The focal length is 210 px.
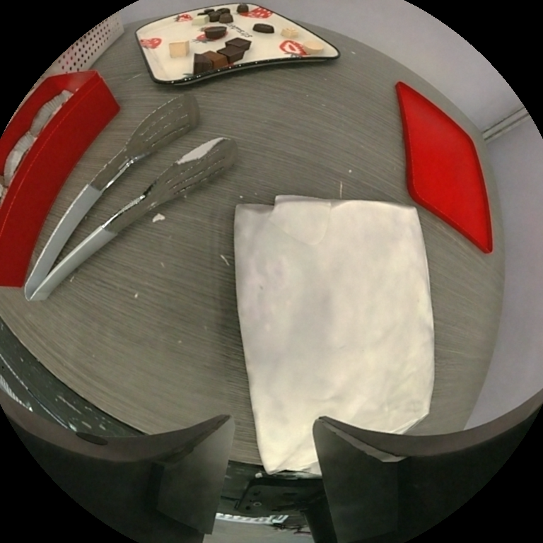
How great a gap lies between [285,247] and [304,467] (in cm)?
20.8

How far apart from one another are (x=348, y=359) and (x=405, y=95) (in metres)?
0.39

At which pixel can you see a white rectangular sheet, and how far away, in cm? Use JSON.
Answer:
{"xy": [330, 284], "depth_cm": 15.0}

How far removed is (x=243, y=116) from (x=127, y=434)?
0.33m

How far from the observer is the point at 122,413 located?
12.5cm

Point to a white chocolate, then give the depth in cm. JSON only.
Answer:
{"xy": [184, 53], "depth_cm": 14.8}

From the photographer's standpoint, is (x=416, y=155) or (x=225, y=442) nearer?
(x=225, y=442)

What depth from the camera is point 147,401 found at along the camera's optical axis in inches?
5.13

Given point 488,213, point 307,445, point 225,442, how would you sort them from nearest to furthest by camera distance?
point 225,442 → point 307,445 → point 488,213

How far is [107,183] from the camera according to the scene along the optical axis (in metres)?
0.13

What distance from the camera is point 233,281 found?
148 mm

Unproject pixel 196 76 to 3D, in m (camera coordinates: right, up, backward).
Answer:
(-0.076, 0.200, -0.137)

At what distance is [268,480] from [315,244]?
230 millimetres

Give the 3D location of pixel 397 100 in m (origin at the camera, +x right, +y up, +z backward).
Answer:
(0.188, 0.255, -0.195)

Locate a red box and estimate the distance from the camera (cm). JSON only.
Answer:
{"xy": [76, 141], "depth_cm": 11.5}

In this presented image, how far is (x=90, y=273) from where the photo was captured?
0.432 ft

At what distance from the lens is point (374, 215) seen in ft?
0.52

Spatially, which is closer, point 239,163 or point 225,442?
point 225,442

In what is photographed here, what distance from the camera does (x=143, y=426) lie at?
0.13m

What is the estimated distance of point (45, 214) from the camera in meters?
0.12
